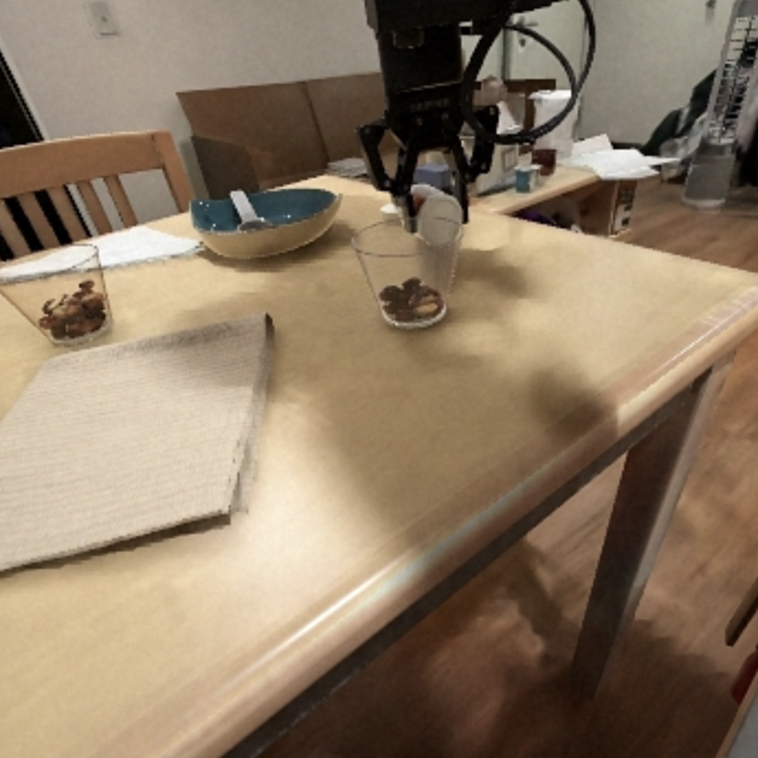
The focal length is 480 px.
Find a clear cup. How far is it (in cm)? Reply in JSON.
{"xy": [409, 291], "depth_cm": 36.1}
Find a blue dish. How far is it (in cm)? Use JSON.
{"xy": [216, 218], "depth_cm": 64.1}
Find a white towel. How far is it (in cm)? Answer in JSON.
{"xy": [201, 411], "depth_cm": 31.1}
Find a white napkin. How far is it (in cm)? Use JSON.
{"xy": [170, 247], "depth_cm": 61.2}
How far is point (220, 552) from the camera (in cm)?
23.4
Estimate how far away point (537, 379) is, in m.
0.320
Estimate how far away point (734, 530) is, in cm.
107.3
